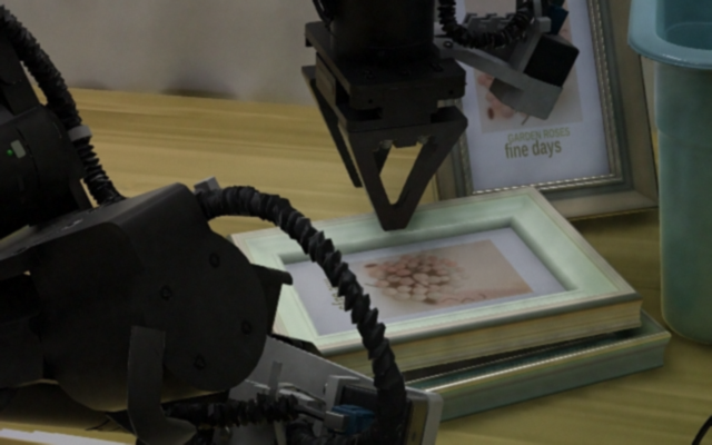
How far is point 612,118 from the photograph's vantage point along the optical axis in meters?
0.854

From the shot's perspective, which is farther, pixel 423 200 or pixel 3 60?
pixel 423 200

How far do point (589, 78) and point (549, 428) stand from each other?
0.285m

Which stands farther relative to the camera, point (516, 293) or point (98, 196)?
point (516, 293)

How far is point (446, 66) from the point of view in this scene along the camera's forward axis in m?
0.719

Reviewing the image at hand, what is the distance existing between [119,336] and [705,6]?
0.515m

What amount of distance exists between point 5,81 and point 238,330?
0.433ft

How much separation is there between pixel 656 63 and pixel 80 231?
336mm

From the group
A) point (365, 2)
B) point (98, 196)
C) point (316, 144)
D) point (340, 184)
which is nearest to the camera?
point (98, 196)

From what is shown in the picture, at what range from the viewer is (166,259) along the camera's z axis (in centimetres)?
44.8

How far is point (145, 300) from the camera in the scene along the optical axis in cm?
43.7

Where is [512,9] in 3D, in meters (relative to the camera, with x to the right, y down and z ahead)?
(0.100, -0.136, 0.853)

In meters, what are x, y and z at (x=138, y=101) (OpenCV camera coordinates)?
(-0.176, -0.098, 1.081)

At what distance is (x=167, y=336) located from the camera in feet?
1.448

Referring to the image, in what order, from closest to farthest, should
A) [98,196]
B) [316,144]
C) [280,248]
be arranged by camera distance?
[98,196] → [280,248] → [316,144]

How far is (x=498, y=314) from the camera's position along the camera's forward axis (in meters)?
0.677

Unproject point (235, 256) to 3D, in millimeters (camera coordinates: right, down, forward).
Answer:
(-43, 12, 472)

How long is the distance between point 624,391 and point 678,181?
11.1 centimetres

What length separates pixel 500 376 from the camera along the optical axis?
2.183 feet

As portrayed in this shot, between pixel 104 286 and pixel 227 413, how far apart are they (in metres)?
0.075

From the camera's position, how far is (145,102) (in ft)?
3.536

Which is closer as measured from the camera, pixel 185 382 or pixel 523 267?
pixel 185 382

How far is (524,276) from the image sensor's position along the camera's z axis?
737 mm
